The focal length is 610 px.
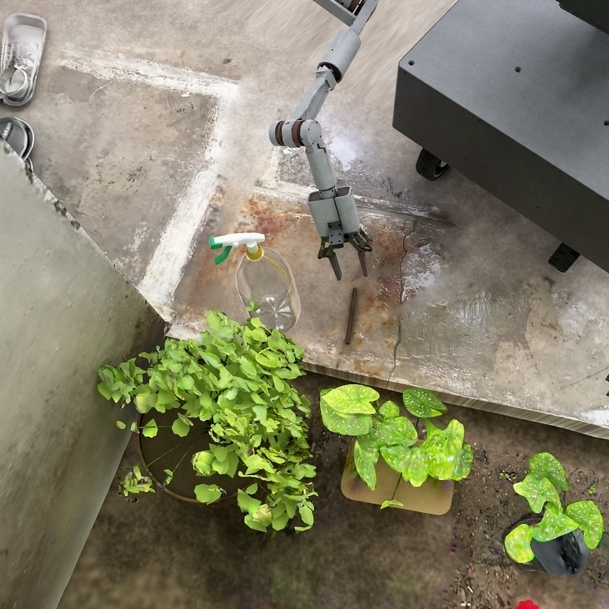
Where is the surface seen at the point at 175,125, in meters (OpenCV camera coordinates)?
(-0.343, -0.475, 1.628)

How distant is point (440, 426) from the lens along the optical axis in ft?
4.65

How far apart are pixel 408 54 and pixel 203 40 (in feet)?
2.56

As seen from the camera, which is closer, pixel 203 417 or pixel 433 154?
pixel 203 417

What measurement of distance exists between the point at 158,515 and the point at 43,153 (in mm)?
988

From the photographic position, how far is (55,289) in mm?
913

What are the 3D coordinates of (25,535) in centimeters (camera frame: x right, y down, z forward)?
(-48.1, 39.8, 105.8)

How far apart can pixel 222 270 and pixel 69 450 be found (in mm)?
544

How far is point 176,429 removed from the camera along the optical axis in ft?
3.61

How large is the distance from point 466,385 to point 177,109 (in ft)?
3.39

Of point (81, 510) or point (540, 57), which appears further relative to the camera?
point (81, 510)

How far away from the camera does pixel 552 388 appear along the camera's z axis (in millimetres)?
1330

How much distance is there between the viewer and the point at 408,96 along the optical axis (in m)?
1.22

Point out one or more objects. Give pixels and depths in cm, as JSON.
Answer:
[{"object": "small steel bowl", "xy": [17, 88], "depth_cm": 171.2}, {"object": "bushy potted plant", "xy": [232, 390], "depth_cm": 108.5}]

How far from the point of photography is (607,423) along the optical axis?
1.30 meters

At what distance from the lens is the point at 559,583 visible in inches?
51.28

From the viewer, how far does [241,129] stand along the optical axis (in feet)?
5.25
